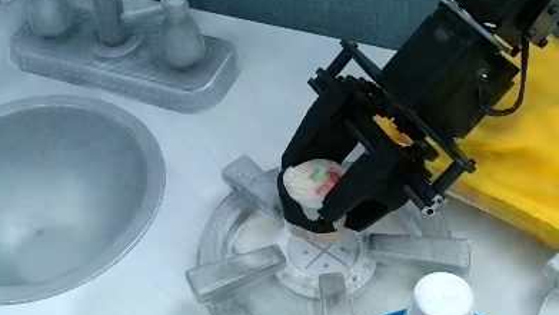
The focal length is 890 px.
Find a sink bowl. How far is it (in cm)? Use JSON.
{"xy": [43, 216], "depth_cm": 57.6}
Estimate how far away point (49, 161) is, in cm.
57.9
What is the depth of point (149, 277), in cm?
46.4
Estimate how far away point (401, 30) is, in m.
0.547
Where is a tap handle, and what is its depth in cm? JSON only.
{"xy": [47, 17], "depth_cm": 57.2}
